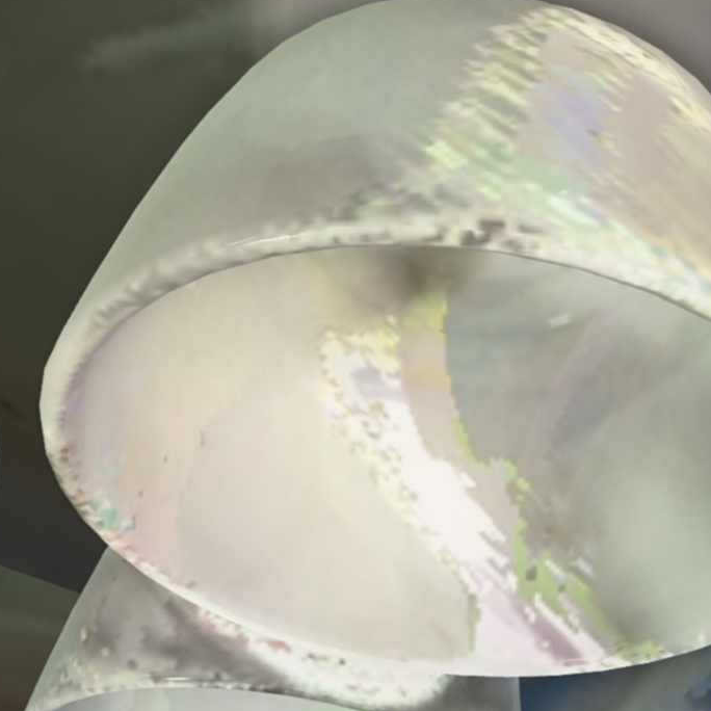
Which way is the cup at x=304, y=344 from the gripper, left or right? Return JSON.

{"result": "left"}

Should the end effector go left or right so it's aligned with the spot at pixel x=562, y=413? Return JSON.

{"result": "right"}

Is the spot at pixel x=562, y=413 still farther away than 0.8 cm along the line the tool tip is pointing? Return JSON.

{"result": true}

